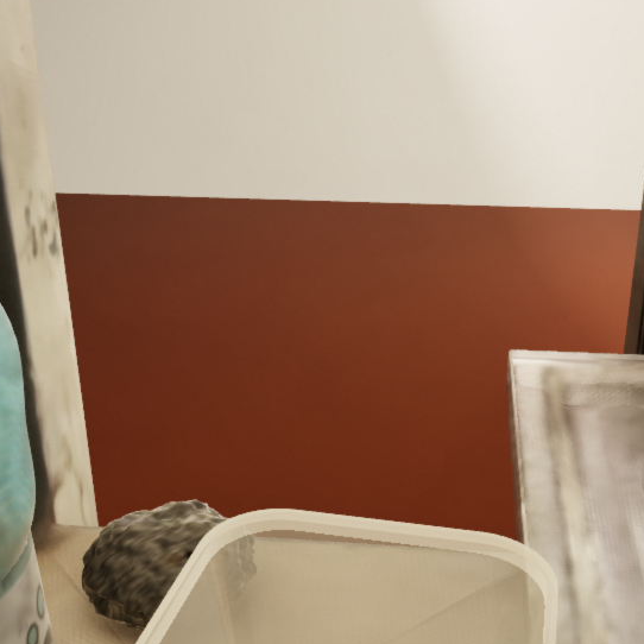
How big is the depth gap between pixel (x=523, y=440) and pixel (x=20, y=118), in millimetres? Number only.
80

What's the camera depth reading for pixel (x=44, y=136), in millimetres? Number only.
497

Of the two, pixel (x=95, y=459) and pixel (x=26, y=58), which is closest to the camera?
pixel (x=26, y=58)

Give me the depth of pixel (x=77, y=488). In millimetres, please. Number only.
553

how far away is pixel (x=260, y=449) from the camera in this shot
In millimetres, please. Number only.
2231

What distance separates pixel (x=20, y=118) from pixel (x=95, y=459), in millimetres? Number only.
1818

